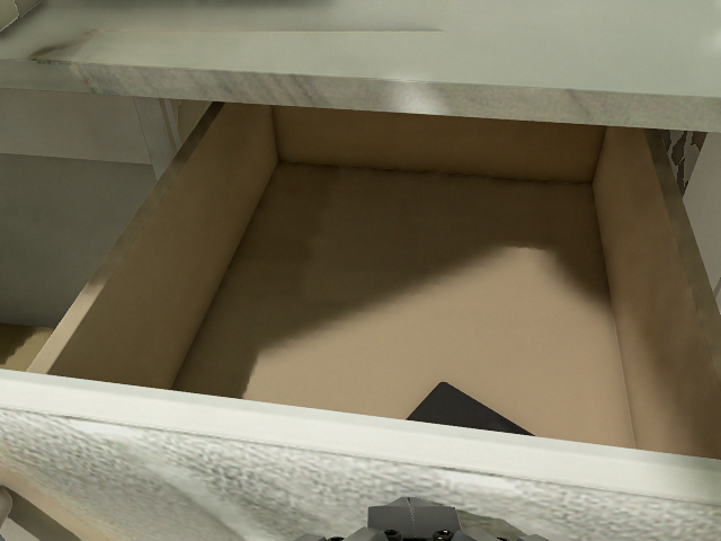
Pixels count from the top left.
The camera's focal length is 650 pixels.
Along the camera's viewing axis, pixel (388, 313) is 44 centimetres out.
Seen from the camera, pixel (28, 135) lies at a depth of 88 centimetres.
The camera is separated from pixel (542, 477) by 20 centimetres.
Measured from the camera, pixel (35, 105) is 84 centimetres away.
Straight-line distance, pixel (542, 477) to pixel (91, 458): 16 centimetres.
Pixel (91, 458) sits 24 centimetres from the camera.
